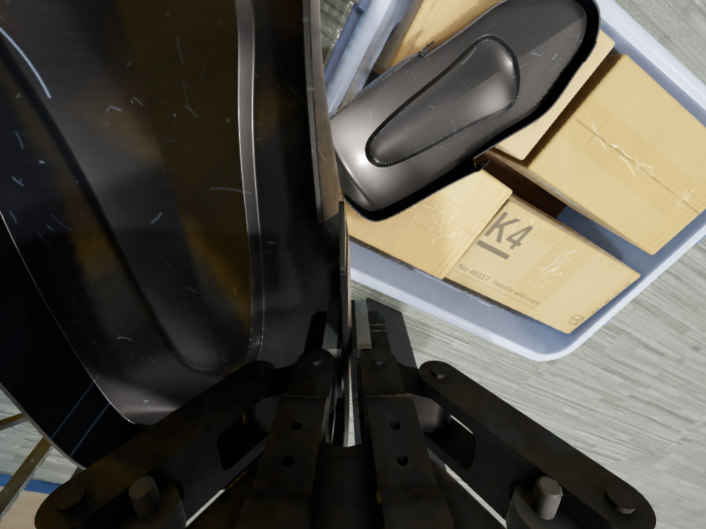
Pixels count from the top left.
### Is the brown cardboard box located at (511, 253) in front of the spot at pixel (175, 259), as seen from the camera?
No.

### Is the black plastic housing located at (387, 131) more than 200mm from where the picture was taken?
Yes.

### Is it the spot at pixel (495, 16) or the spot at pixel (485, 321) that's closer to the camera?
Closer: the spot at pixel (495, 16)

### Is the spot at pixel (43, 40) farther from the camera than the spot at pixel (635, 269)?
No.

### If you stretched a string from the black plastic housing located at (387, 131) straight to the spot at pixel (68, 148), how long would it be (millimetres)?
About 348mm apart.

### What's the distance between the spot at pixel (43, 40) and the brown cardboard box located at (511, 253) (millimetres)?
Looks like 536mm.

### What's the camera depth reading for the spot at pixel (363, 338) (millimetres)?
About 125mm from the camera.

